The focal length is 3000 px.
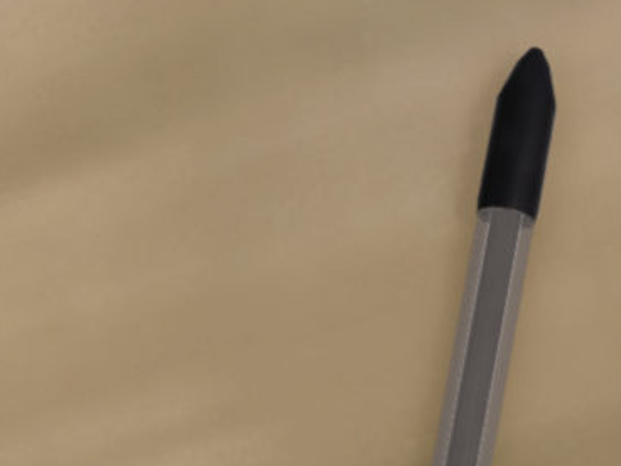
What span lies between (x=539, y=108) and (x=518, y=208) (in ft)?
0.060

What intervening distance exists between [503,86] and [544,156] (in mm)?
14

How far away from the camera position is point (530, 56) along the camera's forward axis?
1.672 ft

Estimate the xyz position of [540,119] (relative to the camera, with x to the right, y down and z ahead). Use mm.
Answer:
(39, -19, 504)

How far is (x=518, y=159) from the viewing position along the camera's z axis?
500 mm

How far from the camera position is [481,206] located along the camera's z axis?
1.642 feet

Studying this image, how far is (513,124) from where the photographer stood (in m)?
0.503

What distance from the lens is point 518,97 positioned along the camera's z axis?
50.4 centimetres

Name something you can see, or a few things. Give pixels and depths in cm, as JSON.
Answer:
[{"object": "pen", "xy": [496, 299], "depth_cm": 49.3}]

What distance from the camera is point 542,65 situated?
509 mm

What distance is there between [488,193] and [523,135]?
12 mm

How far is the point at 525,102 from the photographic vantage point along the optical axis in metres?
0.504

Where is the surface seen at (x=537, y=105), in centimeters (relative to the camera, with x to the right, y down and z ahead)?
(3.8, -2.1, 50.4)

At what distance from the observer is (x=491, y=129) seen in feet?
1.661
